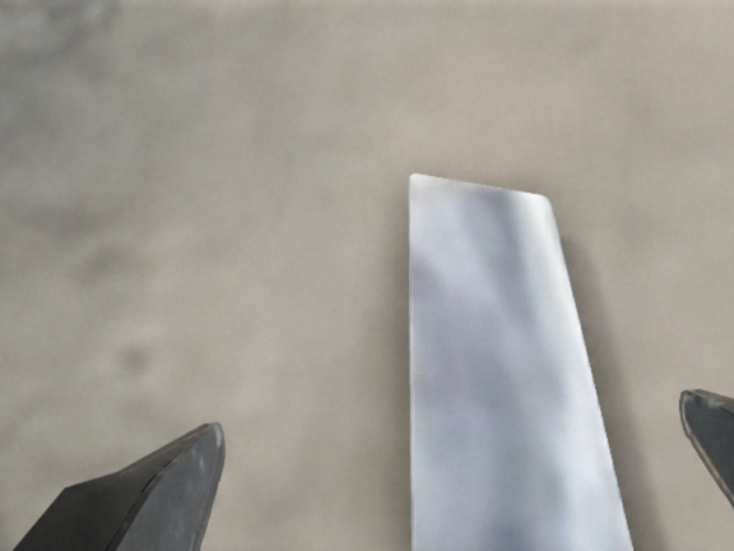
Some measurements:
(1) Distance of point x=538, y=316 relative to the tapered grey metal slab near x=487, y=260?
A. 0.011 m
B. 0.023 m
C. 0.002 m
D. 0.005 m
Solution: B
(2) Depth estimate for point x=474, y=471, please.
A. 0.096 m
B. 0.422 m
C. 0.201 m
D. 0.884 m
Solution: C
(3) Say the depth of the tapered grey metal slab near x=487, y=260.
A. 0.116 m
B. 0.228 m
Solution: B
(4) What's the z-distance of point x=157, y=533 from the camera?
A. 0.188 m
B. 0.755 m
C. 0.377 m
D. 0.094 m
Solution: D
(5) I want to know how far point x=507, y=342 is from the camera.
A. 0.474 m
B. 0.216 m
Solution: B
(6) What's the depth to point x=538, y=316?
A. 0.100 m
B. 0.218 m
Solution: B
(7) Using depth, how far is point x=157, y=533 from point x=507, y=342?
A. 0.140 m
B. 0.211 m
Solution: A
